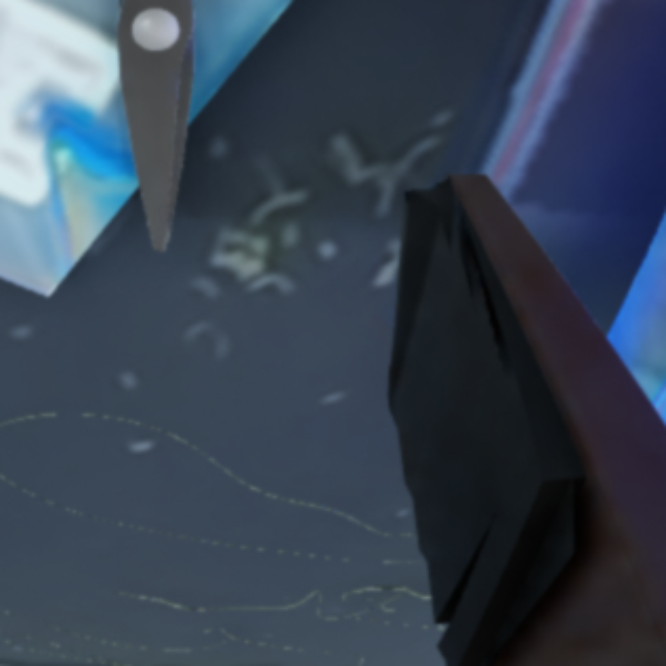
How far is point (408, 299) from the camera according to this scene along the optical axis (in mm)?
79

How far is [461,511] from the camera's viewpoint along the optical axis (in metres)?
0.064

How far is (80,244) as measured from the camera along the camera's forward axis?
0.455 feet

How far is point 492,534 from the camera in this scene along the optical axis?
0.186 feet

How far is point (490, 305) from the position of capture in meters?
0.061

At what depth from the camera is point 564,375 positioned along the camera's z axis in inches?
2.15

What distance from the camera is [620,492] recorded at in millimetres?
47

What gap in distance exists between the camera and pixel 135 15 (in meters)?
0.100

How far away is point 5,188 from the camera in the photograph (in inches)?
4.97
